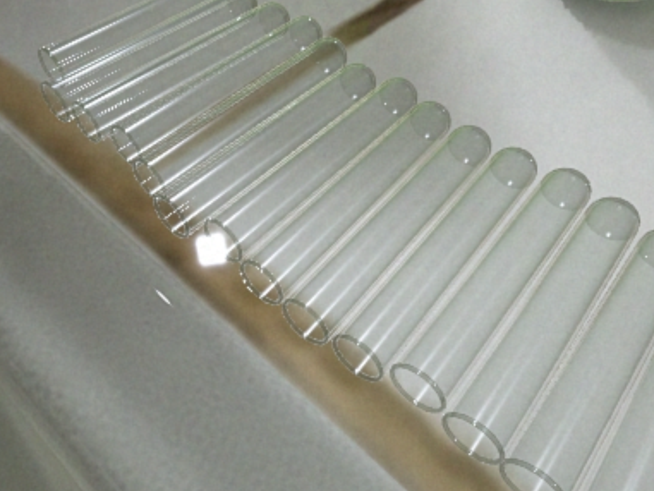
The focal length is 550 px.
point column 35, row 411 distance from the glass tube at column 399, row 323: 6.9 cm
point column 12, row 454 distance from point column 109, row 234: 10.5 cm
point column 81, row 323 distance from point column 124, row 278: 1.2 cm
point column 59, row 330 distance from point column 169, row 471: 3.4 cm
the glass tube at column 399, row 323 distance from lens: 10.5 cm
